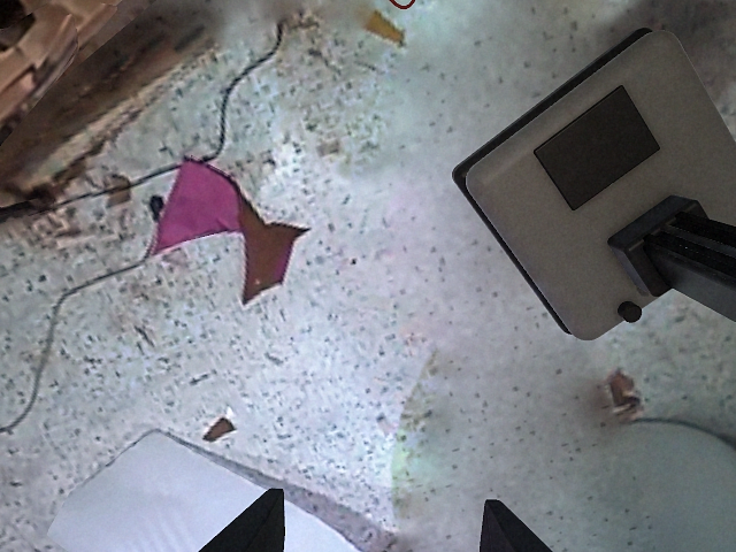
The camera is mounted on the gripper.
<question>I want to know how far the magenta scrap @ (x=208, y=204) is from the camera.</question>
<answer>123.3 centimetres</answer>
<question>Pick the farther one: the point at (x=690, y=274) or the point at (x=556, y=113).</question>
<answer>the point at (x=556, y=113)</answer>
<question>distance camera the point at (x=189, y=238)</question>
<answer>125.6 centimetres</answer>
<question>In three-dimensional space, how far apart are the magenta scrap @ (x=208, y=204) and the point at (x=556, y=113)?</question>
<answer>78.1 centimetres</answer>
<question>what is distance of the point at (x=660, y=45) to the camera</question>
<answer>97.4 centimetres</answer>
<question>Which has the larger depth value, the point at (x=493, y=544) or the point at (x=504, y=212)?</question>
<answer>the point at (x=504, y=212)</answer>
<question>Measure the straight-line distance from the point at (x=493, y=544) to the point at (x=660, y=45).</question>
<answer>112.5 centimetres</answer>
